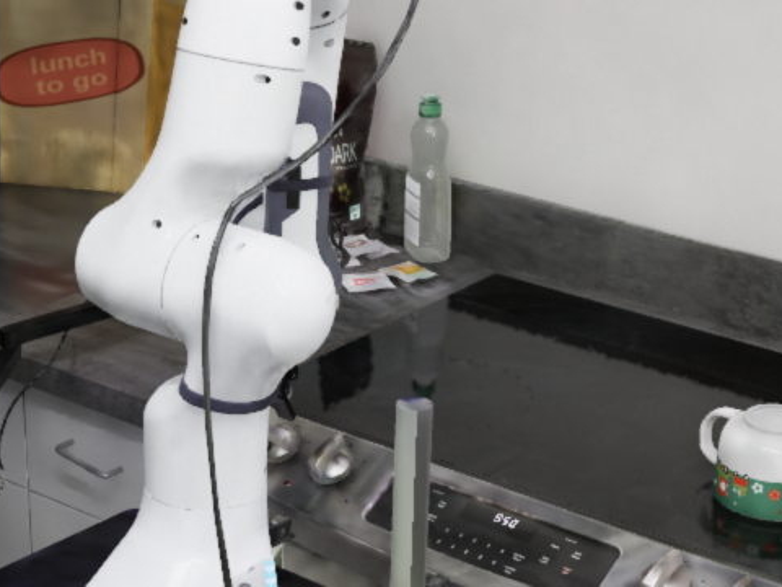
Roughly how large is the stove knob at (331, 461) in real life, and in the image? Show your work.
Real size ≈ 5.1 cm
Edges: (311, 477), (348, 449)
Size in the image = √((348 - 311)² + (477 - 449)²) = 46 px
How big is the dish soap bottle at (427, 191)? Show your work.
Real size ≈ 19.6 cm
Edges: (427, 119), (427, 262)
Size in the image = 262 - 119 = 143 px
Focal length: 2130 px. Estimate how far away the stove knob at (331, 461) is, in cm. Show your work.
Distance from the camera = focal length × real size / size in the image = 2130 × 5.1 / 46 = 236.2 cm
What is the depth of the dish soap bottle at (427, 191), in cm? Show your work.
Distance from the camera = focal length × real size / size in the image = 2130 × 19.6 / 143 = 291.9 cm
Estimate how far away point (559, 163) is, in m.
2.828
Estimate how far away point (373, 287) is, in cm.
280.2
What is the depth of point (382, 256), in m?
2.925
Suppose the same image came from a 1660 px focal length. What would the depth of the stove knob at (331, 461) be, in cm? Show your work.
Distance from the camera = focal length × real size / size in the image = 1660 × 5.1 / 46 = 184.0 cm
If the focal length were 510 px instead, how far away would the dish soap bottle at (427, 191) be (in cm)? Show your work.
Distance from the camera = focal length × real size / size in the image = 510 × 19.6 / 143 = 69.9 cm
